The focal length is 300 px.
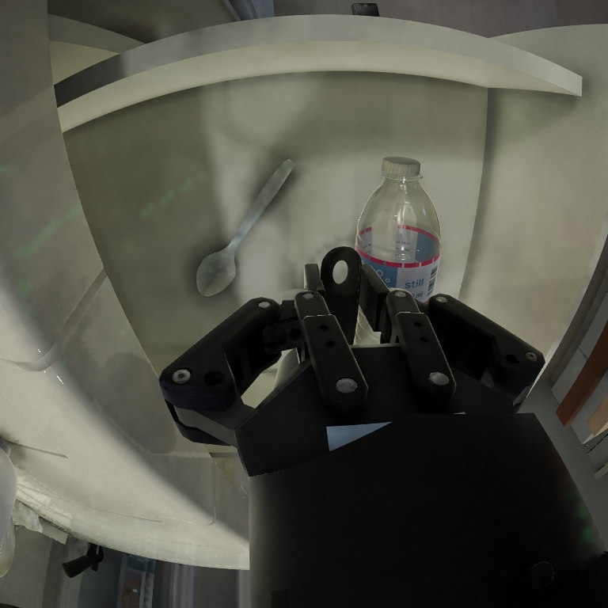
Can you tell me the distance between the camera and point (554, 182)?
0.137m

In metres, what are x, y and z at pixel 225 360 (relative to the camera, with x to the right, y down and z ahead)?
(-0.024, 0.017, 0.089)

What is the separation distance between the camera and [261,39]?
0.267ft

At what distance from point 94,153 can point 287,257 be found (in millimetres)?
185

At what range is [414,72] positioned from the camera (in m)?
0.151

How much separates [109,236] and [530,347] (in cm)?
29.4

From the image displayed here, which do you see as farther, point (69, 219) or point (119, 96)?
point (119, 96)

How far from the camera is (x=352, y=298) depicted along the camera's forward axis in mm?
162

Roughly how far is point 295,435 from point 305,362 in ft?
0.108

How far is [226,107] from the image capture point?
17.2 cm

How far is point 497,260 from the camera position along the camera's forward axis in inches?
8.63

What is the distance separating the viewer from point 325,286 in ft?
0.516

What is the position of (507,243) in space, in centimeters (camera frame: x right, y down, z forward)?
(16.4, -4.9, 20.2)

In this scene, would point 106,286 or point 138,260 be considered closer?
point 106,286

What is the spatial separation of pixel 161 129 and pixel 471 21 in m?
1.094

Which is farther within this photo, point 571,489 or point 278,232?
point 278,232

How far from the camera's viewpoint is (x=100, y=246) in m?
0.224
